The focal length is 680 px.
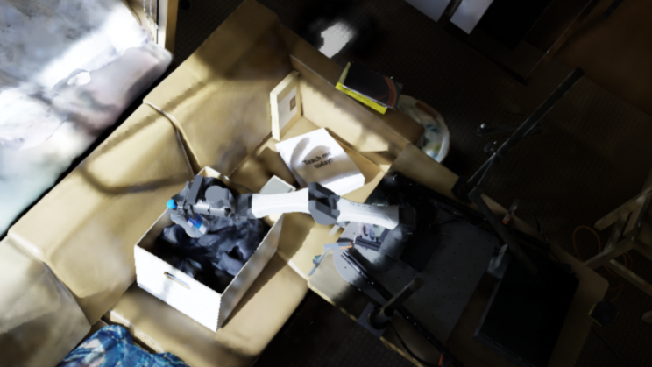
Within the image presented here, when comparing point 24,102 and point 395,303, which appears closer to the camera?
point 395,303

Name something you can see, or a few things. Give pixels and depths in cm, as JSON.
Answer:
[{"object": "white box", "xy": [212, 307], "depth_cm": 211.8}, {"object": "sofa back cushion", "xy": [79, 240], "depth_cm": 196.5}, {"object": "wooden chair", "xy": [649, 236], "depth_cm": 285.0}, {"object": "paper bag", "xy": [339, 176], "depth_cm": 257.7}, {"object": "small box", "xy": [287, 94], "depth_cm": 260.6}]

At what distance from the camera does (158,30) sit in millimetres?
2328

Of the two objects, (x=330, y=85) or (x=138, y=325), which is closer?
(x=138, y=325)

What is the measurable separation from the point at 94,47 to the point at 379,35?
1.733m

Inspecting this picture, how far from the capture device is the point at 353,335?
2.864 m

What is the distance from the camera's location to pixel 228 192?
2.041 meters

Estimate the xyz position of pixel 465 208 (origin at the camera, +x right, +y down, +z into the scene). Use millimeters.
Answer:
(489, 86, 2390)

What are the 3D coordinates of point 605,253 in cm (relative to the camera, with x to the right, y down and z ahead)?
(123.8, 31.0, 302.2)

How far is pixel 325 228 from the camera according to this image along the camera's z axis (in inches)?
100.58

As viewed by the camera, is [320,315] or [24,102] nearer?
[24,102]

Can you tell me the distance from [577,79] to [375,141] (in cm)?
97.1

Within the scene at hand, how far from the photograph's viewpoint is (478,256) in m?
2.342

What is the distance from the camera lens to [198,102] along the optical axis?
7.290ft

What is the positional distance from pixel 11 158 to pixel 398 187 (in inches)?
49.16

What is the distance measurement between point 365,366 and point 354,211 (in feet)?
3.232

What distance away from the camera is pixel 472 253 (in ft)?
7.683

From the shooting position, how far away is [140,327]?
2.232 metres
